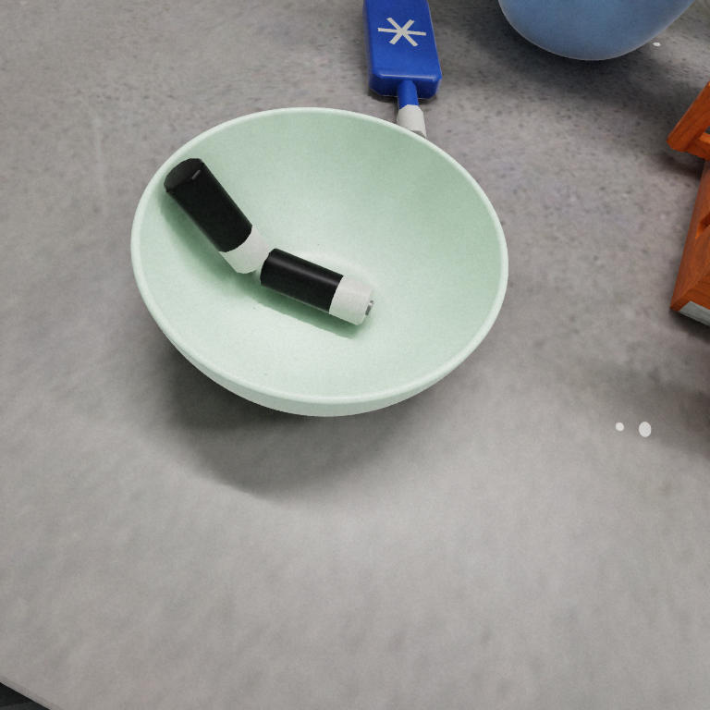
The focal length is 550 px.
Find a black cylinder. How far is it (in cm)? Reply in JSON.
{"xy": [189, 179], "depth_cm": 18.2}
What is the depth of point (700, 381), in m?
0.239
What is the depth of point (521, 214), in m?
0.275
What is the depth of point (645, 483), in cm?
21.3
